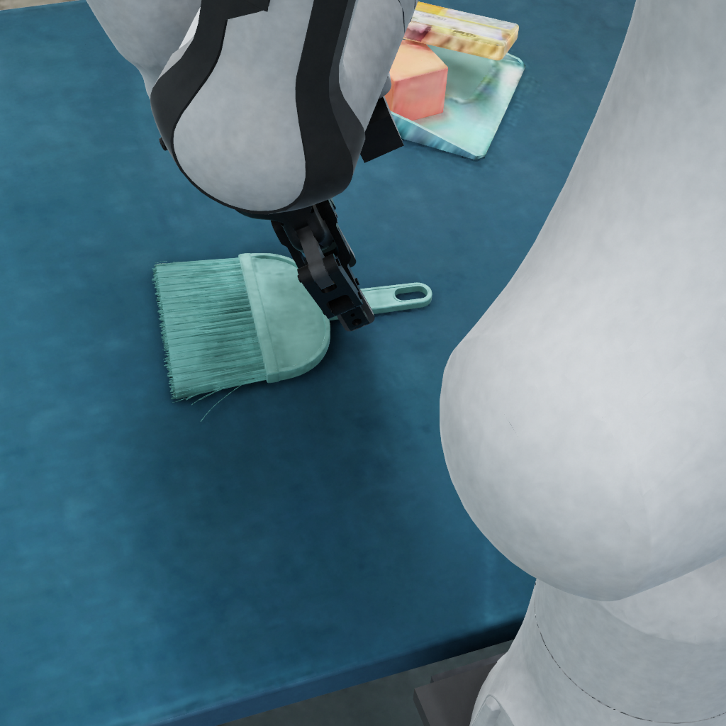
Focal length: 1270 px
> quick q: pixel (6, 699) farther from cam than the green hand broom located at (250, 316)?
No.
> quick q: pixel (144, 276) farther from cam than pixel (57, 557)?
Yes.
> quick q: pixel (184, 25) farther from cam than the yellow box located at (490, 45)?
No.
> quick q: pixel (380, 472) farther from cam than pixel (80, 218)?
No.
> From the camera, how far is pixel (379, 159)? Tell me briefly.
Estimated at 101.5 cm.
